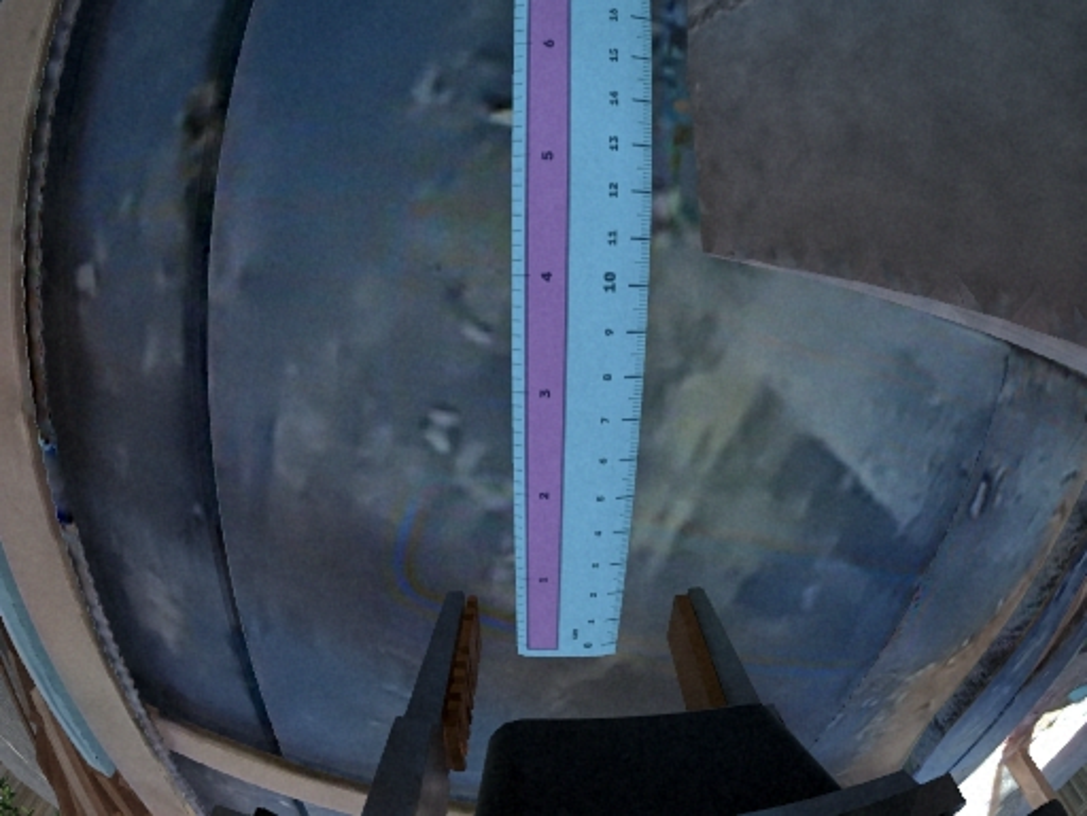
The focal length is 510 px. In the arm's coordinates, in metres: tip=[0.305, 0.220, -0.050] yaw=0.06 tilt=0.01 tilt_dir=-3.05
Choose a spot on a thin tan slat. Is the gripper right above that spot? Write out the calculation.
Thin tan slat: pixel (230, 763)
Going straight down, the gripper lands at: (573, 572)
Offset right in the image ≈ -0.153 m
Offset up in the image ≈ -0.128 m
Image right, in the arm's axes = (cos(yaw), sin(yaw)) = (cos(0.06), sin(0.06)) = (0.998, 0.060)
Image up, in the arm's axes = (-sin(yaw), cos(yaw)) = (-0.060, 0.998)
Move = offset right · image right + offset up · image up = -0.153 · (0.998, 0.060) + (-0.128) · (-0.060, 0.998) = (-0.145, -0.137) m
Goal = tip + move = (0.305, 0.220) + (-0.145, -0.137) = (0.160, 0.083) m
Length of the move = √((-0.145)² + (-0.137)²) = 0.199 m
Lined up (within 0.02 m)? 0.199 ≥ 0.02, so no
